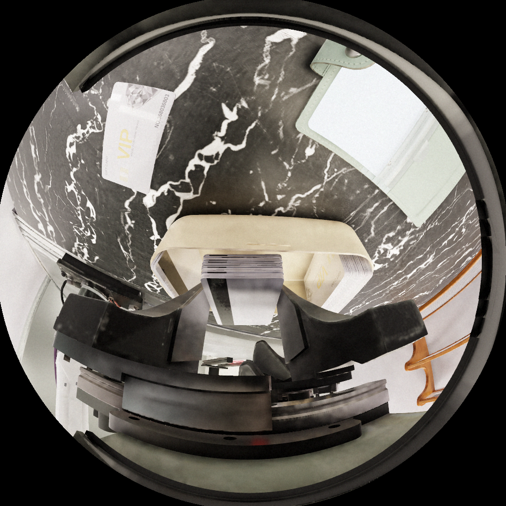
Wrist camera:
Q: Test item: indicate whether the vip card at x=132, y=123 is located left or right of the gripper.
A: left
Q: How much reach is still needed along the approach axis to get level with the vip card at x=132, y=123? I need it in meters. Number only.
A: 0.042
